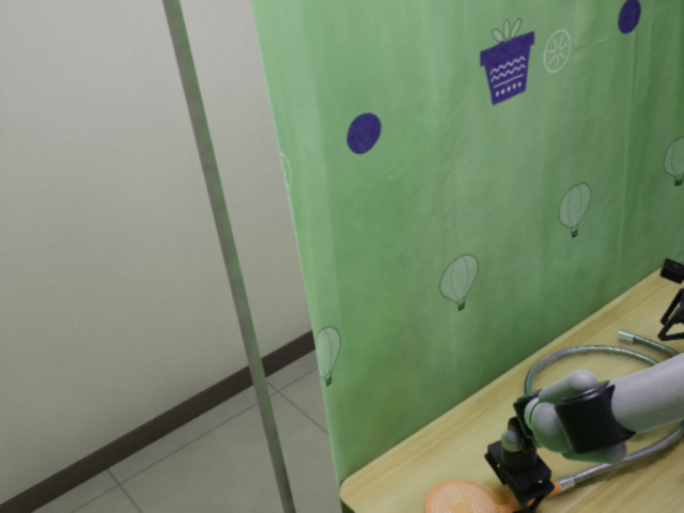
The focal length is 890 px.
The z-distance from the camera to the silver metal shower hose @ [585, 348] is 1.9 m.
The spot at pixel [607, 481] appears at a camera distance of 1.6 m.
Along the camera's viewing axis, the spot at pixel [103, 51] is 2.3 m out.
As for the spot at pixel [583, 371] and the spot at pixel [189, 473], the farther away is the spot at pixel [189, 473].
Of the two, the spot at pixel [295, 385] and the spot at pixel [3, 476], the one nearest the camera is the spot at pixel [3, 476].
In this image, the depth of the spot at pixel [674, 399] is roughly 1.0 m.
